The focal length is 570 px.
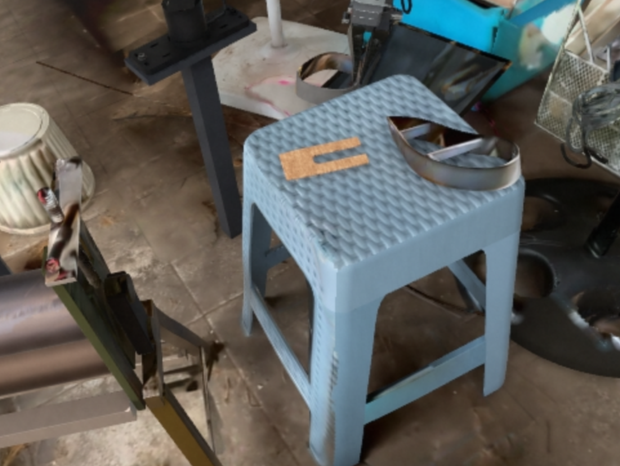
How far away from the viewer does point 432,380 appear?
881 millimetres

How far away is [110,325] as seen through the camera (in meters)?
0.614

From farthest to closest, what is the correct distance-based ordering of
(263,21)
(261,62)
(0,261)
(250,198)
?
(263,21), (261,62), (0,261), (250,198)

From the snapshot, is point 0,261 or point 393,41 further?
point 393,41

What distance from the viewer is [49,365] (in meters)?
0.630

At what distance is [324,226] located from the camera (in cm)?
66.5

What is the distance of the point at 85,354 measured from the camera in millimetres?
633

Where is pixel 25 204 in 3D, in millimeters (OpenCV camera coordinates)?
(-654, -67, 1256)

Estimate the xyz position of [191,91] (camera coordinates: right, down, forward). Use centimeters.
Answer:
(-20.7, -24.6, 99.3)

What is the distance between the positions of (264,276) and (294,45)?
0.807 m

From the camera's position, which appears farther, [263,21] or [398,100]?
[263,21]

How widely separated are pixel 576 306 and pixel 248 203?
631 mm

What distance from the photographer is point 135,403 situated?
67.9 centimetres

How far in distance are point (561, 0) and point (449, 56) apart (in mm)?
280

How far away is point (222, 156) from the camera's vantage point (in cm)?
110.6

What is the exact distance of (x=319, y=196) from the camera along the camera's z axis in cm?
69.8

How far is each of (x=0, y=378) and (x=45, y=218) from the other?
0.752 metres
